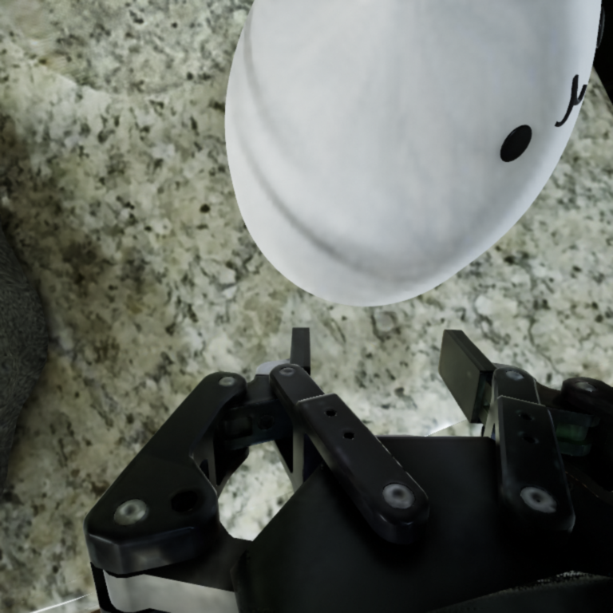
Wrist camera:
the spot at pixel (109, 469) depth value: 19 centimeters
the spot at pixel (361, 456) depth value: 8 centimeters
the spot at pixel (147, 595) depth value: 7 centimeters
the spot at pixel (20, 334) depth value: 18 centimeters
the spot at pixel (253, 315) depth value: 20 centimeters
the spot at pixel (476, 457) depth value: 9 centimeters
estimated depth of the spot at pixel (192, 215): 20 centimeters
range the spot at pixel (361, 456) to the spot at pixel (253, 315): 13 centimeters
